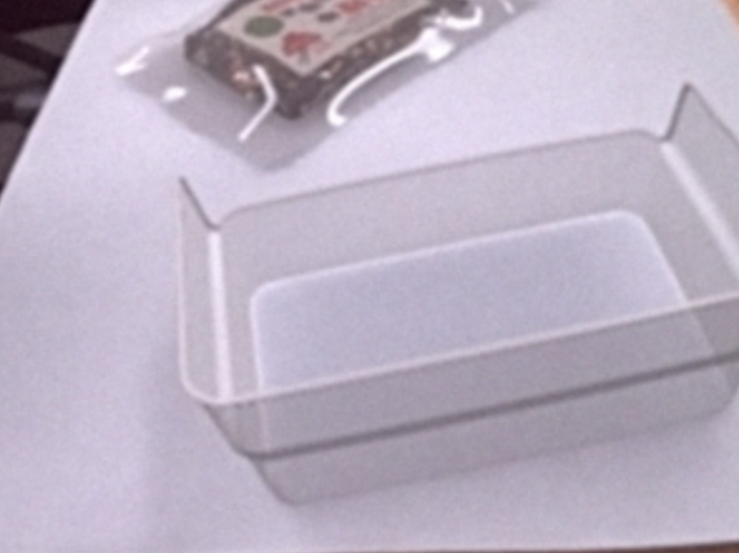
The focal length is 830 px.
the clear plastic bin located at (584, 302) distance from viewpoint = 386 millimeters
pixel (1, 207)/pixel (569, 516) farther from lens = pixel (1, 207)
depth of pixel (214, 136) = 511 millimeters
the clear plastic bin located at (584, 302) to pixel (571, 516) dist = 110 millimeters
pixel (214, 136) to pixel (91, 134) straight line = 93 millimeters
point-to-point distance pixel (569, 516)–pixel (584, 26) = 359 millimeters
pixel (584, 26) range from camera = 548 millimeters
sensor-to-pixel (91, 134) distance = 535 millimeters
